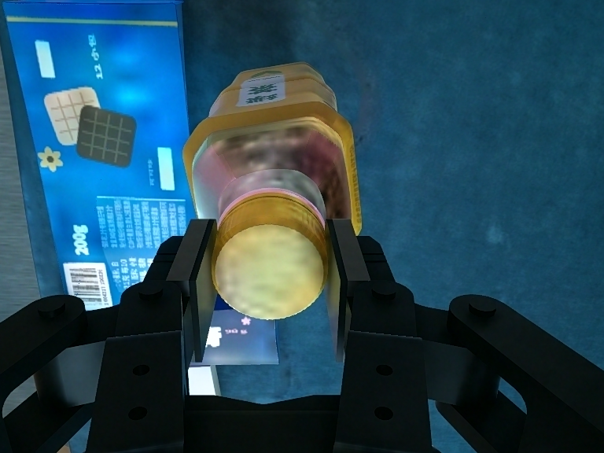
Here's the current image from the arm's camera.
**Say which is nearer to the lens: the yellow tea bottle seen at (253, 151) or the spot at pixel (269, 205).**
the spot at pixel (269, 205)

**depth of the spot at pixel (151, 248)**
35.7 centimetres

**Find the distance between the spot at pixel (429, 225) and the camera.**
41.1 centimetres

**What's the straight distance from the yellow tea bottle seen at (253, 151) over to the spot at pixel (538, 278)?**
34.3 centimetres

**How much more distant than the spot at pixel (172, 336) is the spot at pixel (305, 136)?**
8.3 centimetres

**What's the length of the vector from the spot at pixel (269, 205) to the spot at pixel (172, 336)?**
6.0 centimetres

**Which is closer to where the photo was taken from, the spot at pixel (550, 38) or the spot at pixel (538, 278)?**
the spot at pixel (550, 38)

